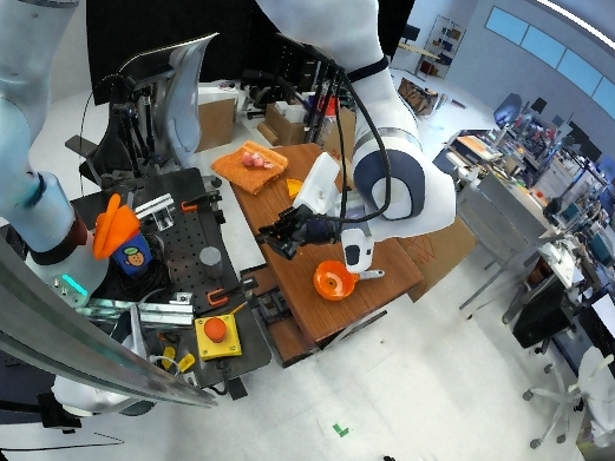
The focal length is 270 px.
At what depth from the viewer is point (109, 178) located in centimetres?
62.2

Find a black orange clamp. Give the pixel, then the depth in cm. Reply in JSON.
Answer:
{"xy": [188, 208], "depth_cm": 62.6}

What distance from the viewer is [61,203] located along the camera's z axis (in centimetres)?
29.3

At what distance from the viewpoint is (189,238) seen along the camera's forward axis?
586 mm

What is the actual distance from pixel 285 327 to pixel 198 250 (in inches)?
29.11

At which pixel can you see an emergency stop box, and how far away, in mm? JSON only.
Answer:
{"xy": [211, 349], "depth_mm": 409}

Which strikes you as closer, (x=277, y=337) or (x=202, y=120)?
(x=277, y=337)

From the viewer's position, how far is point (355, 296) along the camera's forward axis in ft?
1.87

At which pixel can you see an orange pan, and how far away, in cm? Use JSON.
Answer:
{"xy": [331, 287], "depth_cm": 56.5}

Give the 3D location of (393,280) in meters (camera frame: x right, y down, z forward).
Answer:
(0.208, 0.121, 0.617)

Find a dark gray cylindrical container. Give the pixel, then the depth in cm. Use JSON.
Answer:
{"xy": [209, 264], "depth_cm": 48.9}

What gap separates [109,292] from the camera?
454 mm

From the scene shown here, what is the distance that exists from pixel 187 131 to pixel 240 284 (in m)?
0.83

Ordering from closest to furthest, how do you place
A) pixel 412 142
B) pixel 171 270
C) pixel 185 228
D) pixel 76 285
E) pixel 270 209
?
1. pixel 412 142
2. pixel 76 285
3. pixel 171 270
4. pixel 185 228
5. pixel 270 209

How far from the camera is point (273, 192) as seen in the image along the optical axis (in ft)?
2.36

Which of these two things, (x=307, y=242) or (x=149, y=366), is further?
(x=307, y=242)

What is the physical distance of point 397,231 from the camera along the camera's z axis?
0.37 meters

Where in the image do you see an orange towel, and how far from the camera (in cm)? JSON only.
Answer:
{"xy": [257, 177], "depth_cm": 71.3}

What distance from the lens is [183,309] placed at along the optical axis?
0.44m

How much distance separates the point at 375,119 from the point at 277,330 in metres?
1.06

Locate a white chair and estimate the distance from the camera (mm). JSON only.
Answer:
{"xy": [536, 390], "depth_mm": 1032}

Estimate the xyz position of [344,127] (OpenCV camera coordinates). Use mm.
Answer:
(121, -341, 837)

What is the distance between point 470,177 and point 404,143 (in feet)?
4.00
